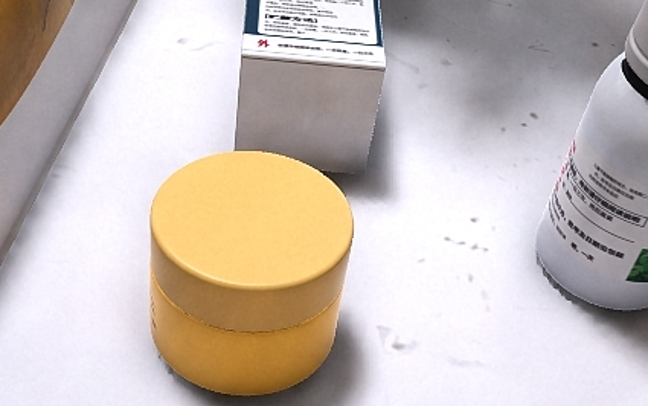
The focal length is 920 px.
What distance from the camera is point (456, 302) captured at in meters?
0.214

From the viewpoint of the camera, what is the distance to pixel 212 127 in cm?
24.8

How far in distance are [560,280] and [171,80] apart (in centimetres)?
12.1

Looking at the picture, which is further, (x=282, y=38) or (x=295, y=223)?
(x=282, y=38)

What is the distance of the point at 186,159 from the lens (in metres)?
0.238

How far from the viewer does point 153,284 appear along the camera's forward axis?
182 mm

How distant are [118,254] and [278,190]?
48 millimetres

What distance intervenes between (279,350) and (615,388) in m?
0.077

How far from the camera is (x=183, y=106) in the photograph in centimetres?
25.3

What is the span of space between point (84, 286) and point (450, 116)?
117 mm

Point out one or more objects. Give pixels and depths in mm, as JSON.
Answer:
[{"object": "yellow round jar", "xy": [278, 354], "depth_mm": 179}, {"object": "white medicine carton", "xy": [282, 106], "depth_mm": 226}, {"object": "white pill bottle", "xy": [644, 200], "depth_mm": 193}]

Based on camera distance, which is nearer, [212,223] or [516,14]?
[212,223]

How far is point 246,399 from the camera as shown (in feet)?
0.615

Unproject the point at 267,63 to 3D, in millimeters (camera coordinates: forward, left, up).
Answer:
(217, 13, 33)

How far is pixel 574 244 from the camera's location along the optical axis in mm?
211

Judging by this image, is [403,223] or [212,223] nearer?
[212,223]

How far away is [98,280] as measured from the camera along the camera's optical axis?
0.672 ft

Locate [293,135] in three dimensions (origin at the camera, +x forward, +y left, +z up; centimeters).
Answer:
(23.2, 0.8, 1.7)
